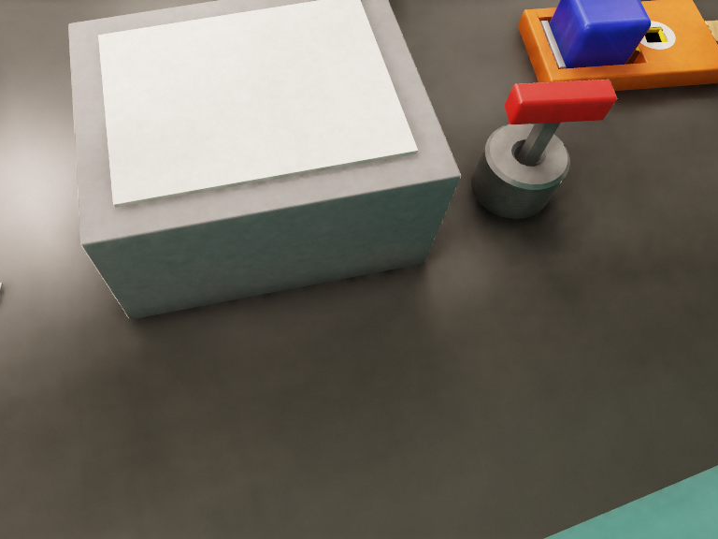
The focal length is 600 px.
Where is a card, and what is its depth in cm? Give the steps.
Position in the image: (209, 77)
Edges: (105, 121), (387, 71)
Size in the image = sqrt((387 - 105)^2 + (121 - 71)^2) = 286 px
True size: about 13.0 cm
Depth = focal length * true size / size in the image = 600 * 13.0 / 286 = 27.3 cm
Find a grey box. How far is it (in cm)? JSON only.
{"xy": [171, 269], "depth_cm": 27.1}
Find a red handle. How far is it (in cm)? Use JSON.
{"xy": [590, 102], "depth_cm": 27.2}
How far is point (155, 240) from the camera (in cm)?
24.7
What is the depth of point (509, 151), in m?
0.32
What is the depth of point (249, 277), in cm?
29.4
